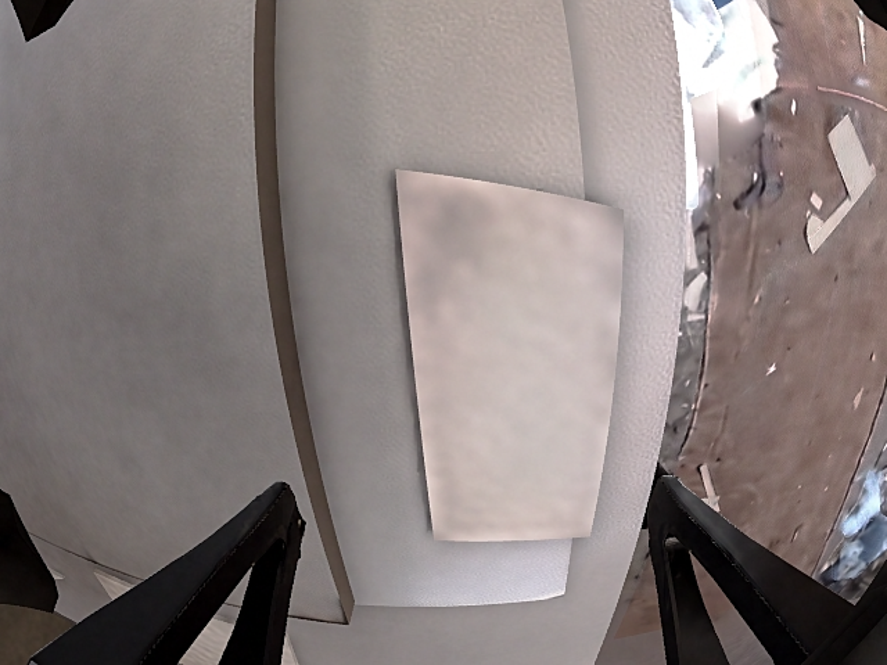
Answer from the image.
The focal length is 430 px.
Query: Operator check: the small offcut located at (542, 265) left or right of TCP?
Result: right
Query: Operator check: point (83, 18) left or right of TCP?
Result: left
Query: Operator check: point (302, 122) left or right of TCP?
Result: left
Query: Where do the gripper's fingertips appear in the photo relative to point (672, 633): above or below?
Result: above
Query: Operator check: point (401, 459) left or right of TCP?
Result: left
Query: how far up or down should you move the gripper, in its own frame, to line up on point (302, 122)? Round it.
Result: up 3 inches
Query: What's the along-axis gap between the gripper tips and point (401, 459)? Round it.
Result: about 2 inches
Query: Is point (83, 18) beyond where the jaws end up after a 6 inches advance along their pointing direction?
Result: no
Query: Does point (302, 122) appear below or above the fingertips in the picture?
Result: above
